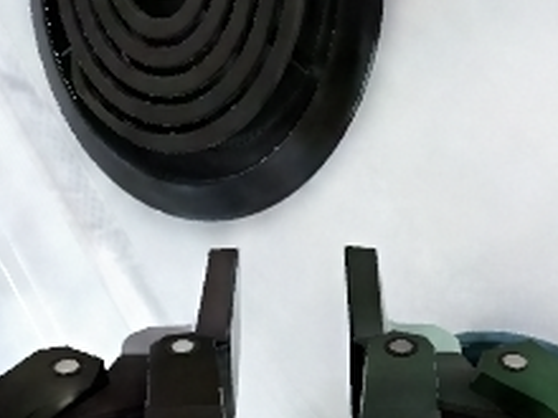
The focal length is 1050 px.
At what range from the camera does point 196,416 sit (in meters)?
0.150

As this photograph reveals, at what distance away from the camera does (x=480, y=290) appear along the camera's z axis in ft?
1.126

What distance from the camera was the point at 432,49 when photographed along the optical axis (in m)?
0.338

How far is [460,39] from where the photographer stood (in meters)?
0.330

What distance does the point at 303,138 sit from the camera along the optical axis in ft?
1.223

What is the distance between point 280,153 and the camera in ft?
1.247

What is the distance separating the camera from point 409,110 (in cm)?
34.8

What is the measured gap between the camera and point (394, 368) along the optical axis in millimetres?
167

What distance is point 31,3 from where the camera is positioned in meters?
0.463
